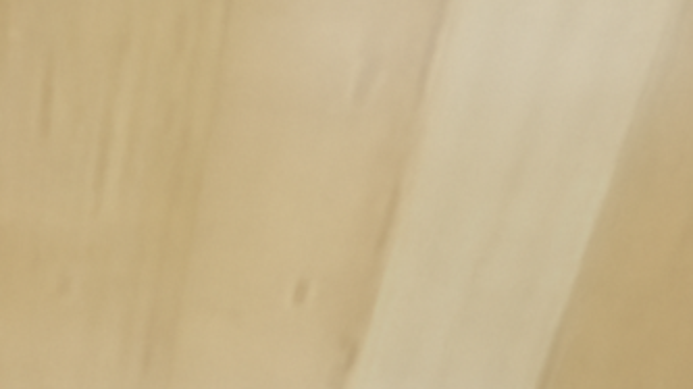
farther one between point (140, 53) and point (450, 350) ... Point (450, 350)
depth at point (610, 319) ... 248 mm
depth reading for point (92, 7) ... 209 mm
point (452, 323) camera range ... 247 mm
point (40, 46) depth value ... 213 mm
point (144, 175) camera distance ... 227 mm
